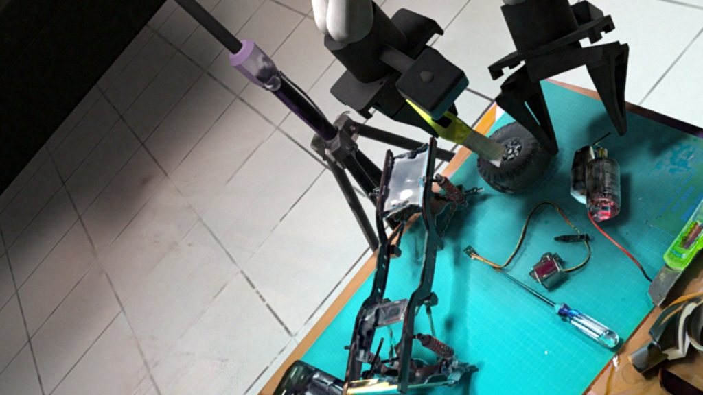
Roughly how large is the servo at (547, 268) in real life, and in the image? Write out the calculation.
True size: about 2.5 cm
Edges: (539, 260), (559, 280)
Size in pixels = sqrt((559 - 539)^2 + (280 - 260)^2) = 28 px
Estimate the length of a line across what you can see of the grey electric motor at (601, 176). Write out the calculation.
True size: about 4.4 cm
Edges: (570, 177), (619, 176)
Size in pixels = sqrt((619 - 570)^2 + (177 - 176)^2) = 49 px
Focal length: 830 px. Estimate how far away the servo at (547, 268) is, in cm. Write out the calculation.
Depth = focal length * true size / size in pixels = 830 * 2.5 / 28 = 74.1 cm
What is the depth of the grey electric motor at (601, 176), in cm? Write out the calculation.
Depth = focal length * true size / size in pixels = 830 * 4.4 / 49 = 74.5 cm
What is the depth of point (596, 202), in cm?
72.7
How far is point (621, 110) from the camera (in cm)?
73.9
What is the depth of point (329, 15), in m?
0.681
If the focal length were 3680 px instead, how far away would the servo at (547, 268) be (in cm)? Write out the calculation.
Depth = focal length * true size / size in pixels = 3680 * 2.5 / 28 = 328.6 cm
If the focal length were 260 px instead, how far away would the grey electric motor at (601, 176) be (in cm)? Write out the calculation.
Depth = focal length * true size / size in pixels = 260 * 4.4 / 49 = 23.3 cm
